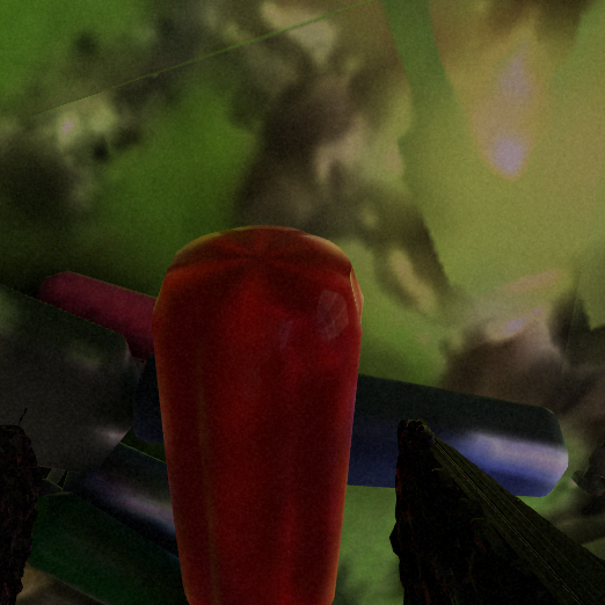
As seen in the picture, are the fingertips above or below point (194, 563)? above
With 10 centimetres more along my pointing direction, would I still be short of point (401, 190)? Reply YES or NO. NO
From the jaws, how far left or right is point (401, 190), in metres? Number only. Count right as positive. +0.040
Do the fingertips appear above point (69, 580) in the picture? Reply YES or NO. YES
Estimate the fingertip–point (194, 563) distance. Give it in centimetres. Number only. 3.1
